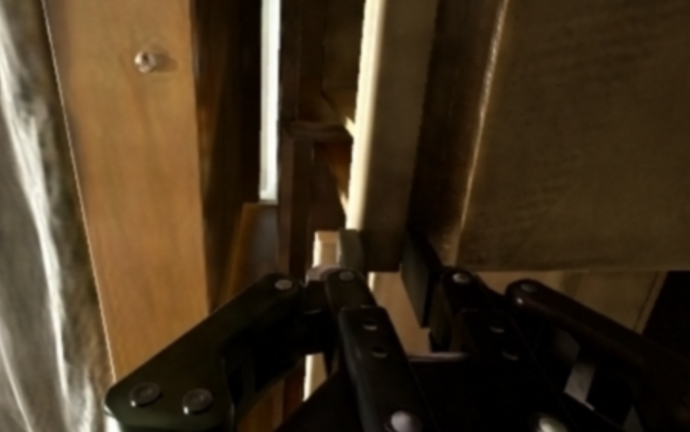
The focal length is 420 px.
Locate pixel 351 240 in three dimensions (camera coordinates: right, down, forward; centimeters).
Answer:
(0.2, 0.9, 15.6)

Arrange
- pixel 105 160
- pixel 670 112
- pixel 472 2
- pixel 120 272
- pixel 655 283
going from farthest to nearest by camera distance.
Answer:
pixel 655 283 → pixel 120 272 → pixel 105 160 → pixel 670 112 → pixel 472 2

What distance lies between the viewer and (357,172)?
16.1cm

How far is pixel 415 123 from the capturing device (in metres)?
0.153

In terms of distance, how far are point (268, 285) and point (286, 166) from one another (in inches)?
21.57

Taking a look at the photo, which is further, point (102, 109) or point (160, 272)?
point (160, 272)

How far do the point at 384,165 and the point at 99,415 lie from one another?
535mm

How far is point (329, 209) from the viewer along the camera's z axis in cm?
82.2

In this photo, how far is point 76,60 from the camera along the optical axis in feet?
1.061

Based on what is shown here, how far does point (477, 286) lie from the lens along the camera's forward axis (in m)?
0.125

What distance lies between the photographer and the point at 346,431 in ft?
0.258

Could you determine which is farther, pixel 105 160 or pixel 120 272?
pixel 120 272

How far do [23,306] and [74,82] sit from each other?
0.817ft

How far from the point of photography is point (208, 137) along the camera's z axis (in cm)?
85.0

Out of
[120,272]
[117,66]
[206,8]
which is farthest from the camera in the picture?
[206,8]

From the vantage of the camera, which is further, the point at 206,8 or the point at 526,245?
the point at 206,8

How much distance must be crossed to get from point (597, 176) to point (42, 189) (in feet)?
1.350

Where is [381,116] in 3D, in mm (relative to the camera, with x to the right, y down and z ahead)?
(13, -35, 150)

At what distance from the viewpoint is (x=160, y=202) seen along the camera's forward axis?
1.263 ft

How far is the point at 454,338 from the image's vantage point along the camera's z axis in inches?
4.38

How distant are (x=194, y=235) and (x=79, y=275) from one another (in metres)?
0.127

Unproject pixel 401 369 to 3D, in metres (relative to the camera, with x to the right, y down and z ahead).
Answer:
(0.011, 0.030, 0.085)

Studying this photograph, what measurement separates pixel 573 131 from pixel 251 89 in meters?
1.647
